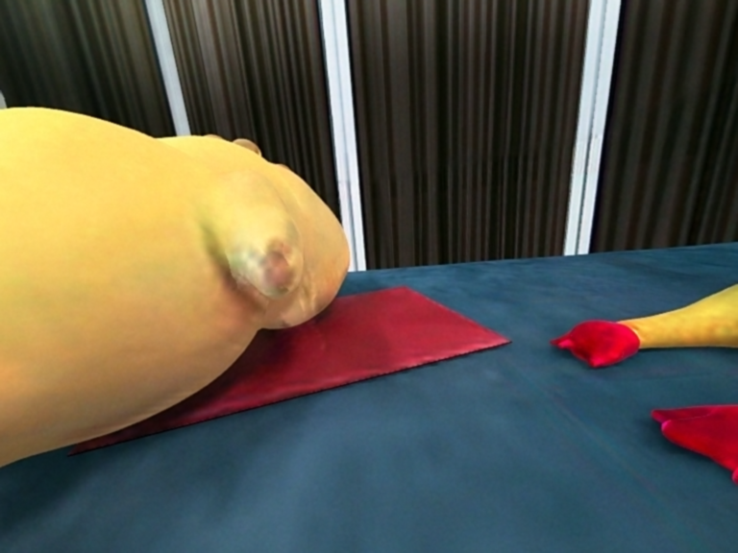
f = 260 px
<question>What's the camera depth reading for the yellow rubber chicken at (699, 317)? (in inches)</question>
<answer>4.2</answer>
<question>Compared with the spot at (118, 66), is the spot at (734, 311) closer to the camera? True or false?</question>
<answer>true</answer>
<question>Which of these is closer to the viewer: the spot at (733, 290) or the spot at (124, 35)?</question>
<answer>spot at (733, 290)</answer>
